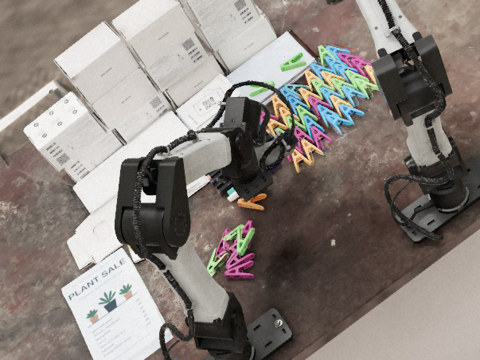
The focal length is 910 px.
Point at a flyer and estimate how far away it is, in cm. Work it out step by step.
Location: (128, 318)
Opposite edges: (79, 325), (147, 292)
Apparent size = sqrt((147 - 79)^2 + (325 - 292)^2) = 76 px
Real size ≈ 14.4 cm
Depth = focal length * real size / apparent size = 910 * 14.4 / 76 = 172.4 cm
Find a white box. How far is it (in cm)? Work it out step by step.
Location: (107, 54)
Opposite edges: (71, 83), (124, 41)
Apparent size = sqrt((124 - 71)^2 + (83 - 41)^2) = 68 px
Real size ≈ 13.0 cm
Depth = focal length * real size / apparent size = 910 * 13.0 / 68 = 174.0 cm
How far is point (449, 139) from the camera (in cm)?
152.3
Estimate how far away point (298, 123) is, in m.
1.819
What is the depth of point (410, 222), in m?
1.566
